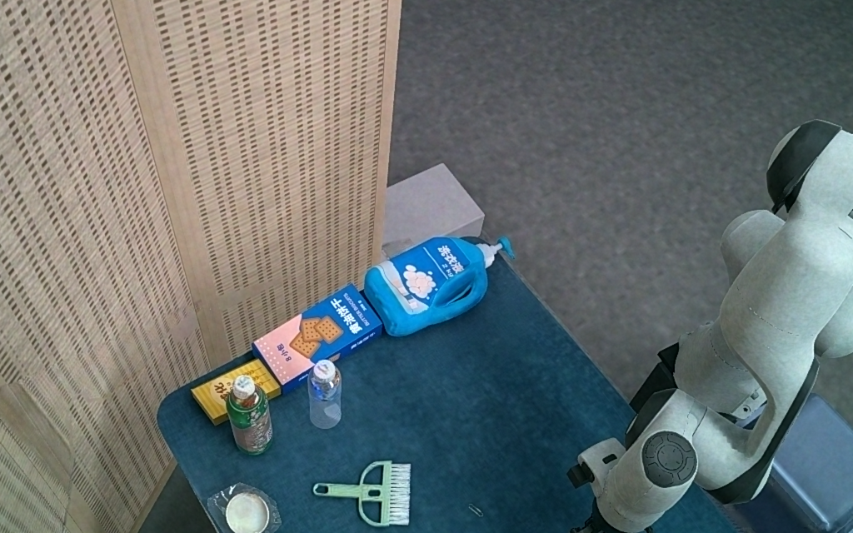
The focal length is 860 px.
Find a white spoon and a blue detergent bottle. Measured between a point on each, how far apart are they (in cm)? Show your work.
White spoon: pixel (251, 507), depth ≈ 136.5 cm
Blue detergent bottle: pixel (419, 288), depth ≈ 152.7 cm
Offset in the image plane ≈ 43.6 cm
Depth offset = 152.7 − 136.5 = 16.2 cm
Distance = √(offset in the image plane² + depth offset²) = √(43.6² + 16.2²) = 46.5 cm
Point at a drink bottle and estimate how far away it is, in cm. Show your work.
Location: (253, 424)
Opposite edges: (231, 424), (269, 416)
Apparent size = √((269 − 231)² + (424 − 416)²) = 39 px
True size ≈ 6.1 cm
Depth = focal length × true size / apparent size = 860 × 6.1 / 39 = 134.5 cm
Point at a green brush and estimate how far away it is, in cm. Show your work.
Location: (404, 474)
Opposite edges: (314, 493), (409, 493)
Apparent size = 409 − 314 = 95 px
True size ≈ 15.4 cm
Depth = focal length × true size / apparent size = 860 × 15.4 / 95 = 139.4 cm
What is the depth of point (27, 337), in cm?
128.5
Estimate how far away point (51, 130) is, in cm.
115.2
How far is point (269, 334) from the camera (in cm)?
149.4
